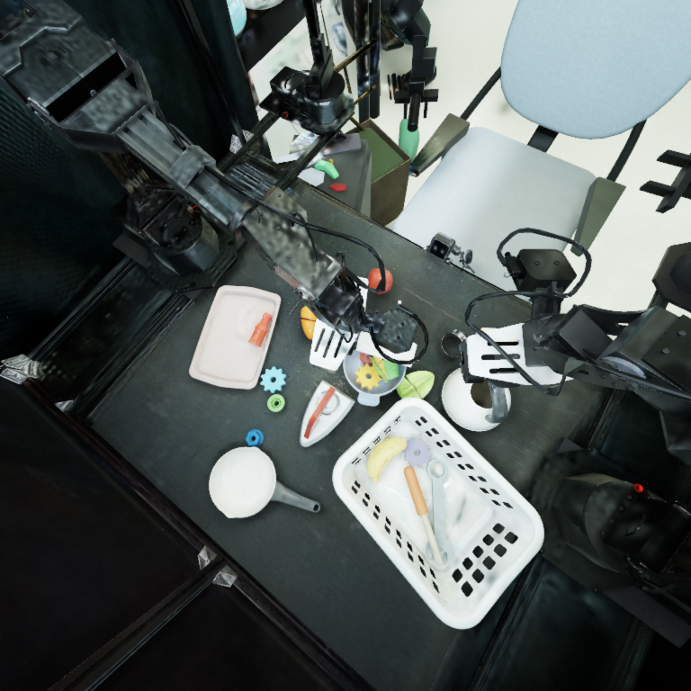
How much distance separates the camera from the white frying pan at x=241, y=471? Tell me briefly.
Looking through the camera, the white frying pan at x=241, y=471 is about 0.579 metres away.
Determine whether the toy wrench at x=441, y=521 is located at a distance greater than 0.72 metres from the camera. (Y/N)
N
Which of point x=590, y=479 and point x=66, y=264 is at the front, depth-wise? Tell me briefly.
Point x=590, y=479 and point x=66, y=264 differ in depth, and the closer of them is point x=590, y=479.
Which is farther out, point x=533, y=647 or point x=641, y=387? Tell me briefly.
Of point x=533, y=647 and point x=641, y=387, the more distant from the viewpoint is point x=533, y=647.
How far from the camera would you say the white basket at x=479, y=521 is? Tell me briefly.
The white basket at x=479, y=521 sits 0.535 metres from the camera.
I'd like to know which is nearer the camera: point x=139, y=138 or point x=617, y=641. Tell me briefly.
Comparing how far point x=139, y=138 and point x=617, y=641 are from the camera, the nearer is point x=139, y=138.
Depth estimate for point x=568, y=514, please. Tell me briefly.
From where the picture was taken, point x=568, y=514 is about 0.475 metres away.
